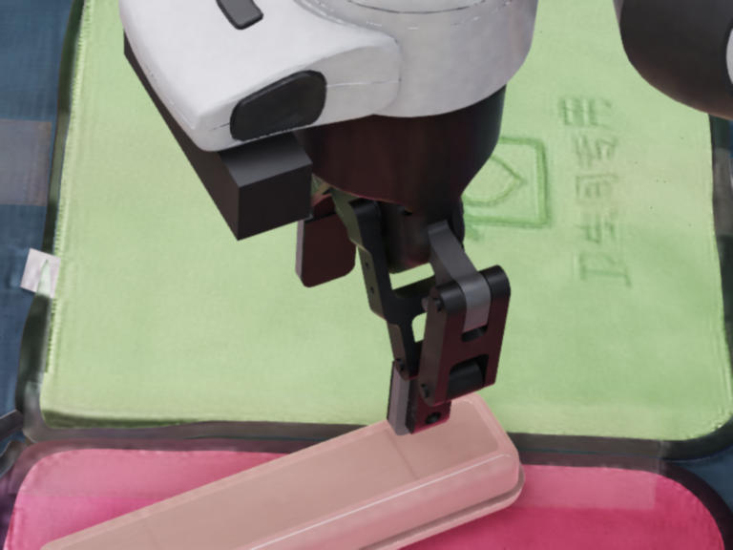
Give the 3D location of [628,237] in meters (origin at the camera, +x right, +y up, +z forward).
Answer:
(0.115, 0.017, 1.194)

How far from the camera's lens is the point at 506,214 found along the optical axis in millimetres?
1199

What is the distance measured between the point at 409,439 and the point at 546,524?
6.6 cm

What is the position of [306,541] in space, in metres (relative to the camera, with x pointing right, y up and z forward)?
(-0.023, -0.102, 1.047)

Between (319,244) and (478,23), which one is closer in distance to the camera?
(478,23)

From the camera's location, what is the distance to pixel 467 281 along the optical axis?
89.6 cm

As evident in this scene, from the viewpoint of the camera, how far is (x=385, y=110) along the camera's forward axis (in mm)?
852

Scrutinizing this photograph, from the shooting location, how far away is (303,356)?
1140 millimetres

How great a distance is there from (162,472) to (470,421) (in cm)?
12.5

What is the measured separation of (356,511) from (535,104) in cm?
26.7

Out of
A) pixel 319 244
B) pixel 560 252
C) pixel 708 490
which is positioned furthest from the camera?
pixel 560 252

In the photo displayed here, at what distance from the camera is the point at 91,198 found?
1192 mm

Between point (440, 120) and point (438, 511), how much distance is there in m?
0.249

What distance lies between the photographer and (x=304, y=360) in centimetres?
113.9

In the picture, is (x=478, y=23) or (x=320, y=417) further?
(x=320, y=417)

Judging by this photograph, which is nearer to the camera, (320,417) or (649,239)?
(320,417)

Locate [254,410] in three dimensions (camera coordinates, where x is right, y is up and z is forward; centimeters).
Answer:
(-4.6, -5.6, 112.0)

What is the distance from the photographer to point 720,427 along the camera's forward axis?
1.128 metres

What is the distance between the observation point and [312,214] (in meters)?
1.000

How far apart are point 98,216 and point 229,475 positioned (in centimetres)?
15.2

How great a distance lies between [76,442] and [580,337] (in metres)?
0.219

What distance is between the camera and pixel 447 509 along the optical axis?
1075 mm

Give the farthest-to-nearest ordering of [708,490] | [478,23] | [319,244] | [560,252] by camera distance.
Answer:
[560,252] → [708,490] → [319,244] → [478,23]
